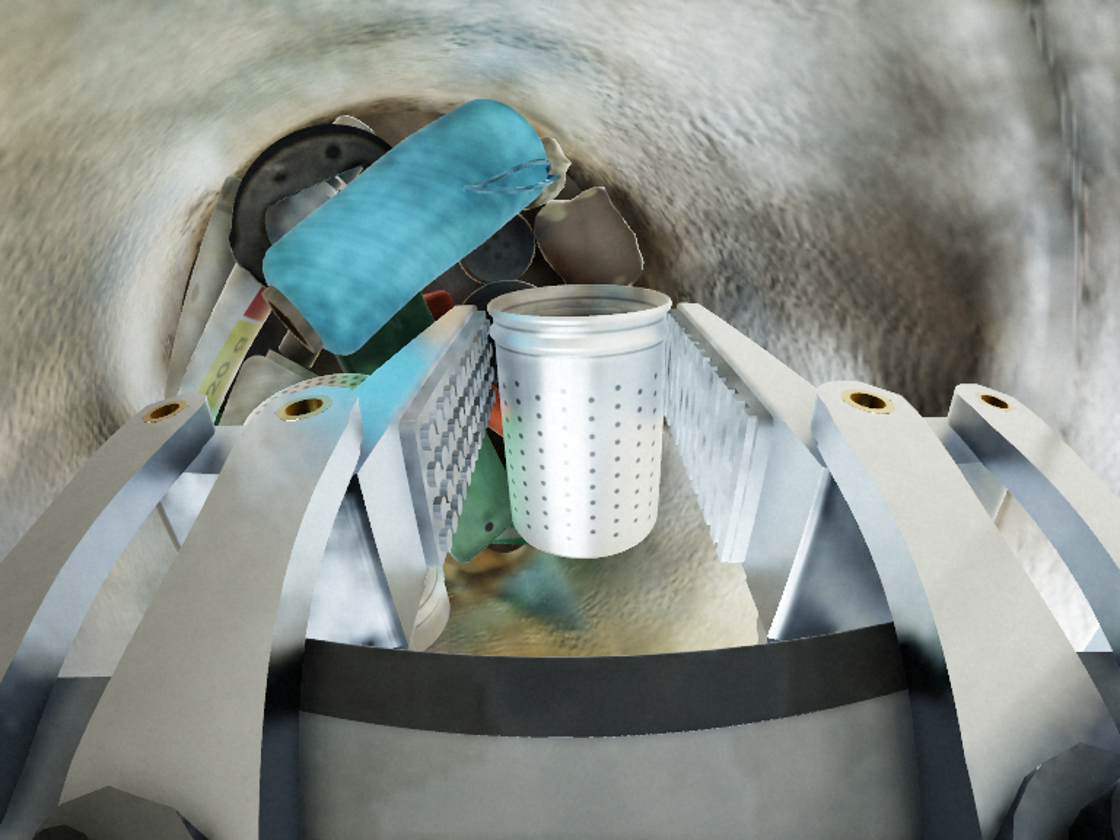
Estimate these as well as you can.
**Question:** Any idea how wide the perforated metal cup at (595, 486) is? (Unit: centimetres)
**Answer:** 3.4

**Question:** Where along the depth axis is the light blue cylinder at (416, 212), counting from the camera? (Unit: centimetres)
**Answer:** 7.4

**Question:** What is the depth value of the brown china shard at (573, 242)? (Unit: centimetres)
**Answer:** 11.4

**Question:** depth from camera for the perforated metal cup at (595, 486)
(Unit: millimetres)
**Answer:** 98

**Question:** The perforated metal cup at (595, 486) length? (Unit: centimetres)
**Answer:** 6.4

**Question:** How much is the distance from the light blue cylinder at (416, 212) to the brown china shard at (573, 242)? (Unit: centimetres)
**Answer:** 4.9

